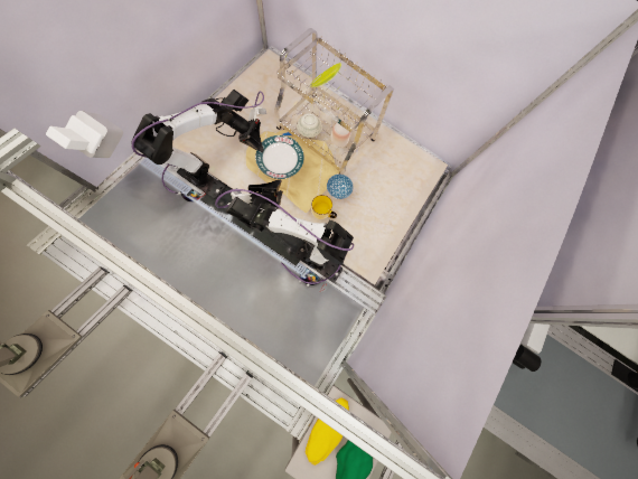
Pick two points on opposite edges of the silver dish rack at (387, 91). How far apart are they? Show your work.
Actual size ≈ 40.7 cm
Edge pixels: (297, 138), (352, 62)
Size in pixels = sqrt((352 - 297)^2 + (138 - 62)^2) = 94 px
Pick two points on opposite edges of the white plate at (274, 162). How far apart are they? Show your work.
Actual size ≈ 19.6 cm
Edge pixels: (255, 157), (304, 157)
Size in pixels = 304 - 255 = 49 px
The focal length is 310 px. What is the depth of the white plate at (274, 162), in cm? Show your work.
Depth = focal length * actual size / size in pixels = 310 * 19.6 / 49 = 124.0 cm
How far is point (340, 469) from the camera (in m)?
1.043
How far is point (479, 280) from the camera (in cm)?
65.3
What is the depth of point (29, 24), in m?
0.792
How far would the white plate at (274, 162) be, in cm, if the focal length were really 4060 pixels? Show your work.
Depth = focal length * actual size / size in pixels = 4060 * 19.6 / 49 = 1624.0 cm
